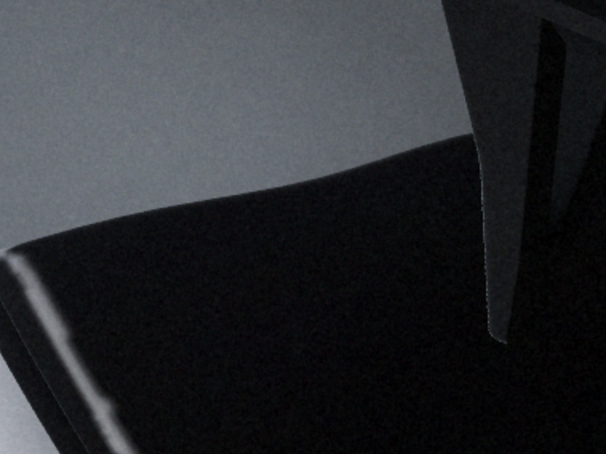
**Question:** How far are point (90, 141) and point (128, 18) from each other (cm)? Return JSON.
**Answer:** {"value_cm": 4.5}

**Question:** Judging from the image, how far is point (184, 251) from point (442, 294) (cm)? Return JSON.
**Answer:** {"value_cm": 4.5}

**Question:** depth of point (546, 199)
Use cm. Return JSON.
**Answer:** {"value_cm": 42.2}

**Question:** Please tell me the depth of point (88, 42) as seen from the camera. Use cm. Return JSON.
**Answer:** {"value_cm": 68.6}

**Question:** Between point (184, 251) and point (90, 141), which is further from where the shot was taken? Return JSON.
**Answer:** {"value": "point (90, 141)"}

